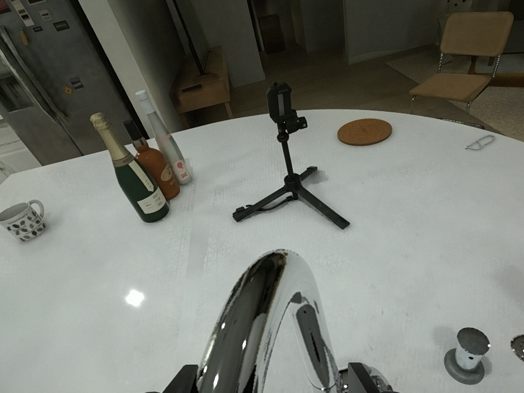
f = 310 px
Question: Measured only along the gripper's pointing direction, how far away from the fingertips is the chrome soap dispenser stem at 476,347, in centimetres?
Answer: 25.2 cm

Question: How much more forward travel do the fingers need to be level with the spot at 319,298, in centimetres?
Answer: 11.9 cm

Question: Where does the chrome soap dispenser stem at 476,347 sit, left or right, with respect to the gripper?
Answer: right

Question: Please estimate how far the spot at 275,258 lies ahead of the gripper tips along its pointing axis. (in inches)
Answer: 0.9 in

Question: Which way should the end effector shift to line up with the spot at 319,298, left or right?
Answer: right

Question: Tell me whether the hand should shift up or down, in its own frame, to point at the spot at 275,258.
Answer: up

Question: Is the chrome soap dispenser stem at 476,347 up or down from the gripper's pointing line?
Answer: down

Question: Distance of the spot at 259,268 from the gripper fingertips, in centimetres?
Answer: 5.6 cm

